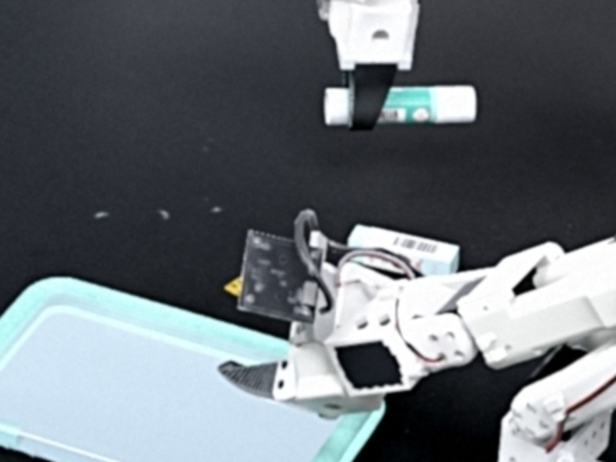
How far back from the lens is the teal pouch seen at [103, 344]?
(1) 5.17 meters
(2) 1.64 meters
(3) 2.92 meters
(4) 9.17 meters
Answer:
(2) 1.64 meters
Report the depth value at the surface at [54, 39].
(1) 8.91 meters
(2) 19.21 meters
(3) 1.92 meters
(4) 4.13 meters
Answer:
(3) 1.92 meters
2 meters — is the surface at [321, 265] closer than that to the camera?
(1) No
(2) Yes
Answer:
(2) Yes
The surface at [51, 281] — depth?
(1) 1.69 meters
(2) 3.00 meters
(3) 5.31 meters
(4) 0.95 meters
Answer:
(1) 1.69 meters
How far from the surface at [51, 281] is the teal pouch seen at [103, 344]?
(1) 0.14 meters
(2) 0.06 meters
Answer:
(2) 0.06 meters
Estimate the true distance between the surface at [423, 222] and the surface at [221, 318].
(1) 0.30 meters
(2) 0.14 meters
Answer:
(2) 0.14 meters
